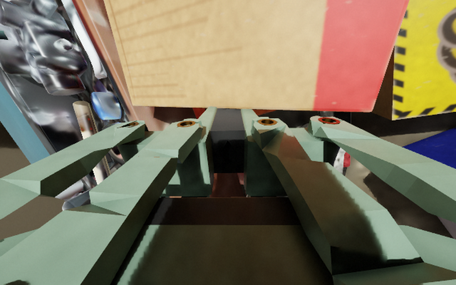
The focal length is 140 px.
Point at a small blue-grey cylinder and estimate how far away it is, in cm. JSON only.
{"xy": [107, 101], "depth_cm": 19.4}
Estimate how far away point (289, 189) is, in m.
0.02
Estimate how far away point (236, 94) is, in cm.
7.7
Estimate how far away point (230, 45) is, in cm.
7.0
